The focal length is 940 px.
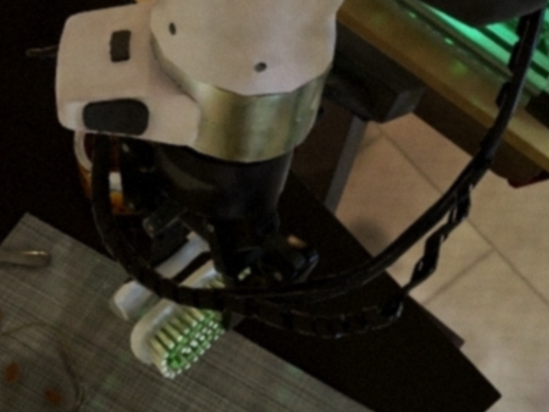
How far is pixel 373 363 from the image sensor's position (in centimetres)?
81.8

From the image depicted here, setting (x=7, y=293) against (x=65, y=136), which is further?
(x=65, y=136)

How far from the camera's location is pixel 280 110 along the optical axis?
437 mm

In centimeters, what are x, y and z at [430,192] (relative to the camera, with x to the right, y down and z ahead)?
(29.2, -2.5, 175.8)

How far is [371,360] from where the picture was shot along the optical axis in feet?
2.686

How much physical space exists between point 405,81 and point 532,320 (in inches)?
48.63

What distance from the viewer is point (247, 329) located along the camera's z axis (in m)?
0.821

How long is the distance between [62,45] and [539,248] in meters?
1.404

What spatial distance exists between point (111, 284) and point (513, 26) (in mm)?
513

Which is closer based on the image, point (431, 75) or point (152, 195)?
point (152, 195)

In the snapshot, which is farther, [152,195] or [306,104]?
[152,195]

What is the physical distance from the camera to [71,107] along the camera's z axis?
44.1 cm

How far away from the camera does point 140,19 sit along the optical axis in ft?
1.528

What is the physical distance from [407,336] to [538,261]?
955 millimetres

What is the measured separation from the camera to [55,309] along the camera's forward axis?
2.657ft

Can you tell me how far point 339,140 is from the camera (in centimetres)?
122.4

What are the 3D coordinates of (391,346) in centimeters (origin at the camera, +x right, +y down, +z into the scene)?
(10.4, 12.5, 82.7)

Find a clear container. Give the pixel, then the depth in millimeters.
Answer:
(49, 353), 788 millimeters
